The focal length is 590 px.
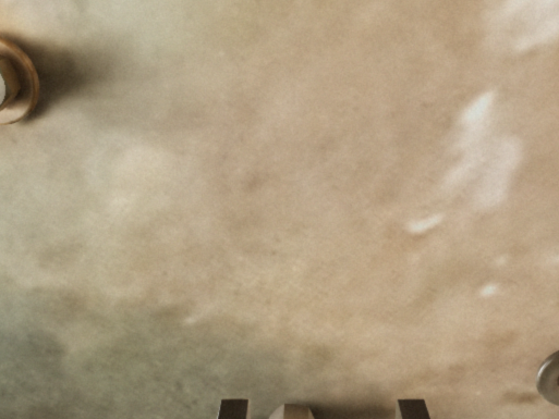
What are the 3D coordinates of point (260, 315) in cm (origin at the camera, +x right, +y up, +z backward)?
(-0.6, -3.3, -18.6)

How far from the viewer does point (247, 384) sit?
0.197m

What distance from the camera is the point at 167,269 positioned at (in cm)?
18.0

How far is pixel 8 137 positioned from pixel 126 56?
0.041m

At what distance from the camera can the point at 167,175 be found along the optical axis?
0.167m

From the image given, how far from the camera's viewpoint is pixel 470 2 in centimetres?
14.4

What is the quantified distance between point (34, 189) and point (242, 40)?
73mm

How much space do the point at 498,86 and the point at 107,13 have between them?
0.335ft

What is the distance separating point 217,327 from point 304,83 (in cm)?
8.2

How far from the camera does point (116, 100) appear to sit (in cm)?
15.9

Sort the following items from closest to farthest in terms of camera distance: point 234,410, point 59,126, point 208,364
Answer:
point 234,410, point 59,126, point 208,364

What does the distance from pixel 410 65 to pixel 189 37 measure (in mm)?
57

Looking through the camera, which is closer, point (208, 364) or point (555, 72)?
point (555, 72)

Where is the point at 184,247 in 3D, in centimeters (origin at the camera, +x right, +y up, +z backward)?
(-2.8, -1.1, -17.7)

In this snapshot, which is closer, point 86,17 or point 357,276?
point 86,17

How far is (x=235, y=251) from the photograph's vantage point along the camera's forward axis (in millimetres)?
177

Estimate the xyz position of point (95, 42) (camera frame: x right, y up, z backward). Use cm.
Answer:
(-4.7, 4.3, -15.3)

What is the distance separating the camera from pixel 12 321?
0.190 meters

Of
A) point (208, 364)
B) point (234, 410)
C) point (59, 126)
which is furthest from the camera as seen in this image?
point (208, 364)

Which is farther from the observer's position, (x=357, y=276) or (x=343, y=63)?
(x=357, y=276)

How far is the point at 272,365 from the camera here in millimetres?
194

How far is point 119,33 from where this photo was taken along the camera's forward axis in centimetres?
15.1

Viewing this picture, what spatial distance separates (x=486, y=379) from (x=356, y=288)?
0.183 feet
